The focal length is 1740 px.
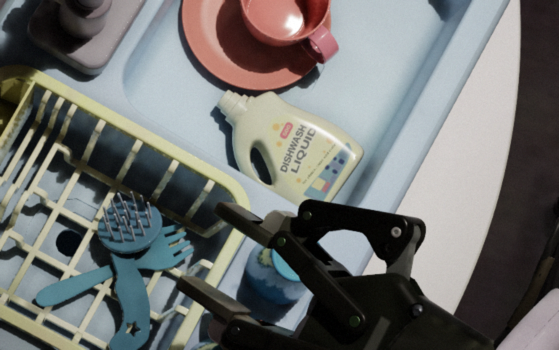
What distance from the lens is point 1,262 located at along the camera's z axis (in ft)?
3.50

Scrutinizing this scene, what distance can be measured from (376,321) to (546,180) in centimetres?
150.7

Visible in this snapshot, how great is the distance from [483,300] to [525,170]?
0.19 metres

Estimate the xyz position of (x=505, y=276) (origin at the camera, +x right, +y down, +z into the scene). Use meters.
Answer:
(0.298, 0.134, 2.285)

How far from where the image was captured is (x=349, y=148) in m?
1.10

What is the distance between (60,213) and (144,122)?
0.08 metres

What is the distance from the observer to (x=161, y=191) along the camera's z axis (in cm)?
107.1

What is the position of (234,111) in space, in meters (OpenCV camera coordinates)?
(-0.028, -0.040, 1.096)

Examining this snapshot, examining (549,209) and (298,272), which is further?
(549,209)

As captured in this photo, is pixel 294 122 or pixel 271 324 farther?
pixel 294 122

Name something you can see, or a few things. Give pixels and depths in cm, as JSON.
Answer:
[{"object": "toy kitchen utensil", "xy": [142, 227], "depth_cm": 105.7}, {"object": "toy soap bottle", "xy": [319, 168], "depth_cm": 109.3}, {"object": "toy fork", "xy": [143, 260], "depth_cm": 107.4}, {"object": "yellow dish rack", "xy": [13, 88], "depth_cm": 104.5}]

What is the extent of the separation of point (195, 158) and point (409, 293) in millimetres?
229

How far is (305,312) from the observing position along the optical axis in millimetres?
1037

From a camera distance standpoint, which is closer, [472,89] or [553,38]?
[472,89]

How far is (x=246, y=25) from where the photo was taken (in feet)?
3.63

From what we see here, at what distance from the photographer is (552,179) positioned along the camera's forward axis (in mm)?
2328

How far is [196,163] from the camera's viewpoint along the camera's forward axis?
40.76 inches

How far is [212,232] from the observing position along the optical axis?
1070mm
